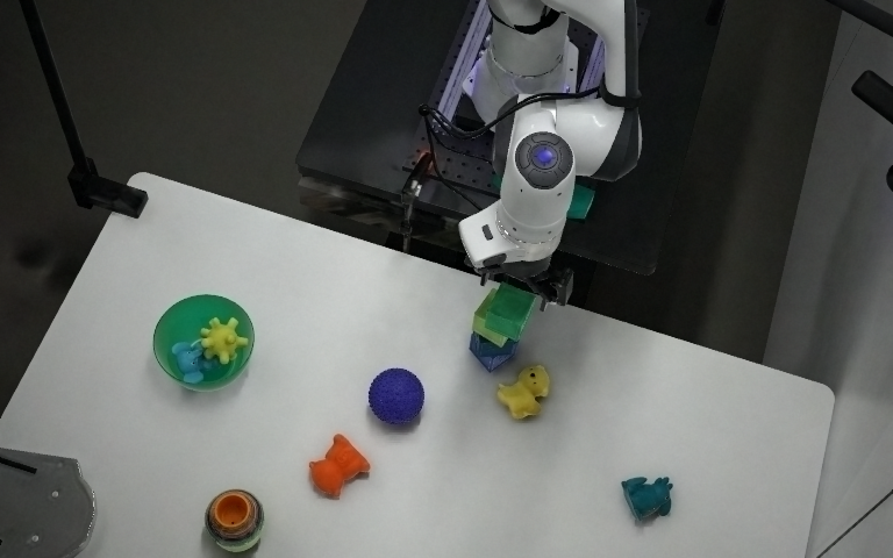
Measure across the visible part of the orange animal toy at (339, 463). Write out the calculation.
Physical size ≈ 8.1 cm
Edge pixels: (316, 486), (356, 448)
Size in the image = √((356 − 316)² + (486 − 448)²) = 55 px
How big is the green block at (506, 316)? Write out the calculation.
Physical size ≈ 7.4 cm
Edge pixels: (499, 333), (519, 288)
Size in the image = √((519 − 499)² + (333 − 288)²) = 49 px
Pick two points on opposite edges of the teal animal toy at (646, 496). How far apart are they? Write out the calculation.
Physical size ≈ 6.5 cm
Edge pixels: (626, 501), (669, 492)
Size in the image = √((669 − 626)² + (501 − 492)²) = 44 px
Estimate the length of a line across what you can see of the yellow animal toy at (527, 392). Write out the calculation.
Physical size ≈ 7.6 cm
Edge pixels: (507, 405), (548, 381)
Size in the image = √((548 − 507)² + (405 − 381)²) = 48 px
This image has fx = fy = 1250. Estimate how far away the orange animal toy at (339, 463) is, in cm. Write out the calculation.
Distance = focal length × physical size / size in the image = 1250 × 8.1 / 55 = 184.1 cm
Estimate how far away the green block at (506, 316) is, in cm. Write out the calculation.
Distance = focal length × physical size / size in the image = 1250 × 7.4 / 49 = 188.8 cm
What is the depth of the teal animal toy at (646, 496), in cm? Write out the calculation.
Distance = focal length × physical size / size in the image = 1250 × 6.5 / 44 = 184.7 cm
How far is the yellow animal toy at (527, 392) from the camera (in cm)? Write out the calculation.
Distance = focal length × physical size / size in the image = 1250 × 7.6 / 48 = 197.9 cm
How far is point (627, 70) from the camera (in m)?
1.49
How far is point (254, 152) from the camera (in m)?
3.03
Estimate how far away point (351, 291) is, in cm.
202.9
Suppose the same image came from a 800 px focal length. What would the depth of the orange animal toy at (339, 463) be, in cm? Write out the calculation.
Distance = focal length × physical size / size in the image = 800 × 8.1 / 55 = 117.8 cm
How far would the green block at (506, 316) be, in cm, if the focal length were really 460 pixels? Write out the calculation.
Distance = focal length × physical size / size in the image = 460 × 7.4 / 49 = 69.5 cm
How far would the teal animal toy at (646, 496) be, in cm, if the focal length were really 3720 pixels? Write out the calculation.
Distance = focal length × physical size / size in the image = 3720 × 6.5 / 44 = 549.5 cm
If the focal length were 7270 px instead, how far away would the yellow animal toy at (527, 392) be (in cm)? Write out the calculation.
Distance = focal length × physical size / size in the image = 7270 × 7.6 / 48 = 1151.1 cm
